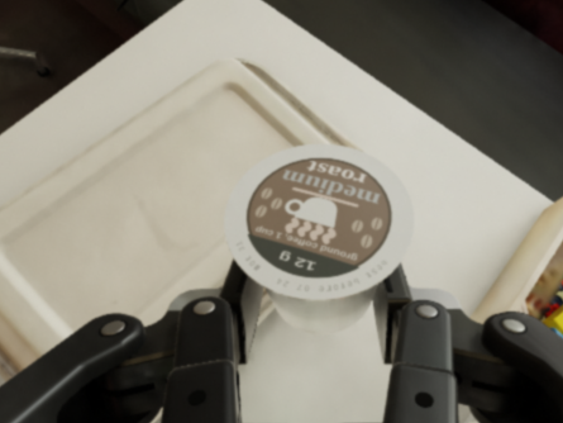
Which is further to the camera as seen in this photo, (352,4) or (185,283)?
(352,4)

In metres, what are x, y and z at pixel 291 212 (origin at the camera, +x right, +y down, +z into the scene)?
(0.003, 0.000, 0.114)

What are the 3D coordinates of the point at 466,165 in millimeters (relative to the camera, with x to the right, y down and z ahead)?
(157, -39, 347)

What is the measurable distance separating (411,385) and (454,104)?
712 millimetres

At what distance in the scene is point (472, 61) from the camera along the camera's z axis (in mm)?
733

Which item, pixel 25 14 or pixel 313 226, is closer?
pixel 313 226

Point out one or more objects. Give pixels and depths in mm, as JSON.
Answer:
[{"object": "white container", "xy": [308, 222], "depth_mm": 111}]

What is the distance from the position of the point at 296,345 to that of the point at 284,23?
286mm

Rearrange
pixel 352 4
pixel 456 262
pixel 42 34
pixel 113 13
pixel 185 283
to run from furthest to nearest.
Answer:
1. pixel 42 34
2. pixel 113 13
3. pixel 352 4
4. pixel 456 262
5. pixel 185 283

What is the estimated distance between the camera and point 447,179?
34.1 centimetres

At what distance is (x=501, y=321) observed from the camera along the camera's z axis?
0.291 feet

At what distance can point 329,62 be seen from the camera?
1.256 ft

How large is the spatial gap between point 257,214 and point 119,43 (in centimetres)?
136.9

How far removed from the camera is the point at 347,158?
0.124 meters

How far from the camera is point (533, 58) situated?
29.19 inches

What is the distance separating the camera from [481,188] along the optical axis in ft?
1.111

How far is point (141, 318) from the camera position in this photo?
0.718ft

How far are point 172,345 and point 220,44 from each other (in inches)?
13.30
